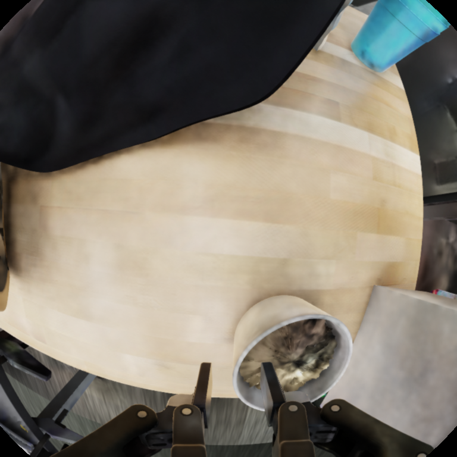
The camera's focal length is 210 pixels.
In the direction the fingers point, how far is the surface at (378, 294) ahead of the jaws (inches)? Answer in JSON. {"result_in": 1.9}
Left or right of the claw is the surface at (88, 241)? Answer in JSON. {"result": "left"}
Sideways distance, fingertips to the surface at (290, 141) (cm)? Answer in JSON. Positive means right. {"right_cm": 4.7}
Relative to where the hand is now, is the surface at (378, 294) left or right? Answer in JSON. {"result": "right"}
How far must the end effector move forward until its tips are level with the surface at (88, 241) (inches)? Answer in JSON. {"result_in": 1.7}
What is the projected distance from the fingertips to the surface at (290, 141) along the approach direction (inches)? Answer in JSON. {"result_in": 2.2}
